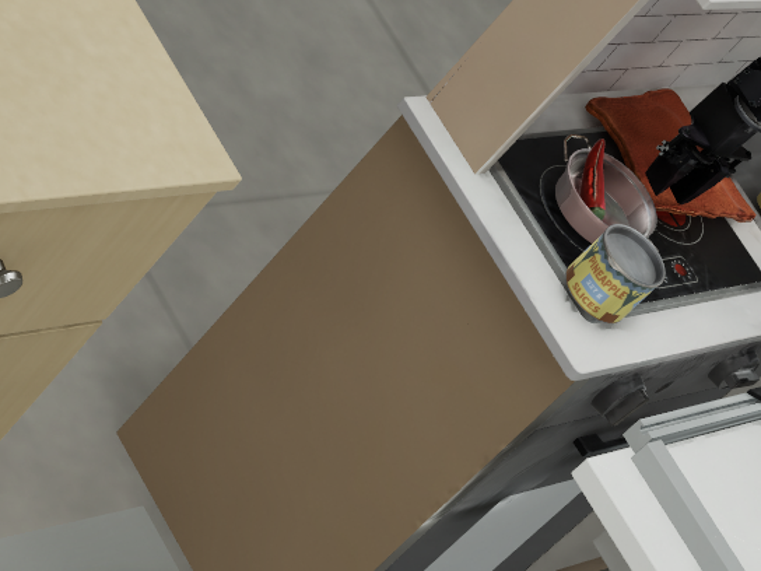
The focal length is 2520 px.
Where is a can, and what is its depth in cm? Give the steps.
Location: (584, 282)
Opposite edges: (579, 256), (630, 310)
Apparent size = √((630 − 579)² + (310 − 256)²) = 74 px
Actual size ≈ 6.2 cm
Depth = focal length × actual size ÷ apparent size = 2520 × 6.2 ÷ 74 = 211.1 cm
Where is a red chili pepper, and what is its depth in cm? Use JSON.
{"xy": [593, 182], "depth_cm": 217.4}
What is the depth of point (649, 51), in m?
2.33
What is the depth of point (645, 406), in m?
2.27
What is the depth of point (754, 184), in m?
2.51
